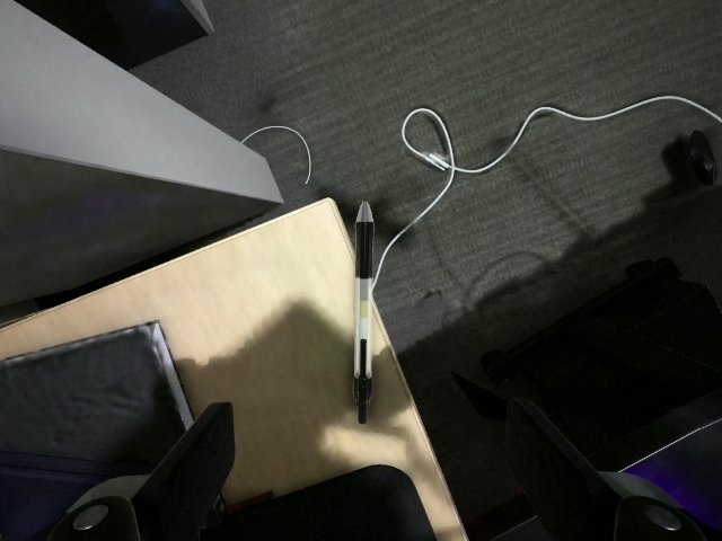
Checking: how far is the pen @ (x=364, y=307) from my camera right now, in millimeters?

about 201 mm

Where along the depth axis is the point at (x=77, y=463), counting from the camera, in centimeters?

about 21.1 cm

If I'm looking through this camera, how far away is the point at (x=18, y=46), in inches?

about 9.6 in

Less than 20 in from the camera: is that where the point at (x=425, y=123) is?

no

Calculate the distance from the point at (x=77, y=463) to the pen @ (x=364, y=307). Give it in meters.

about 0.209 m

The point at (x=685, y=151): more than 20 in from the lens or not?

yes

